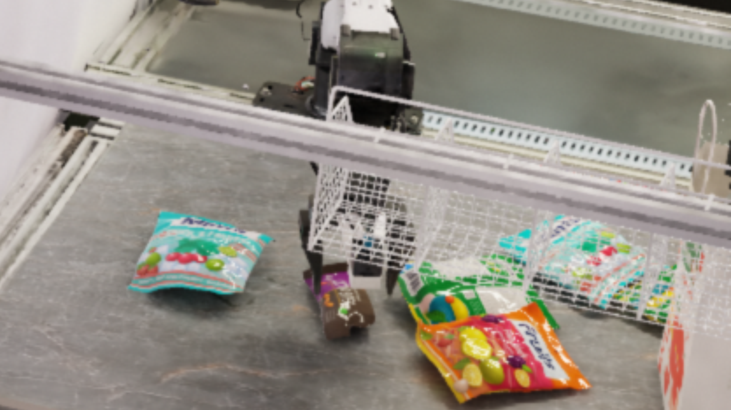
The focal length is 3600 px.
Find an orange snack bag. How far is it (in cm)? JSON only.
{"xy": [509, 349], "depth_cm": 378.7}
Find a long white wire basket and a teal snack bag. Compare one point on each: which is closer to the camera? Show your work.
Long white wire basket: at (437, 228), depth ≈ 343.9 cm
Teal snack bag: at (184, 247), depth ≈ 392.8 cm
Compare the depths: 343.9 < 392.8
Closer: long white wire basket
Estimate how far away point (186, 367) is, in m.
3.771
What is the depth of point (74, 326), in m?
3.832
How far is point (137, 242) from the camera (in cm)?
400.9
